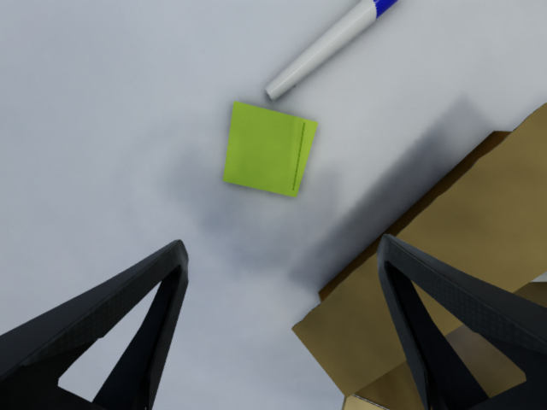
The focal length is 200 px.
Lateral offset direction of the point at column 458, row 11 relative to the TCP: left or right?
Right
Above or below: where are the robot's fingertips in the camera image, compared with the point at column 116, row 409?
Above
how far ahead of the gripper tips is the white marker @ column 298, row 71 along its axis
124 mm
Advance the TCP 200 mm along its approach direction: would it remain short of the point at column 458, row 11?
Nope
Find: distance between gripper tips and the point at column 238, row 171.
119 mm
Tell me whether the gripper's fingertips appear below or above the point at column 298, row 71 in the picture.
Below
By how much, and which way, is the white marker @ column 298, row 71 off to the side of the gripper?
17 mm right
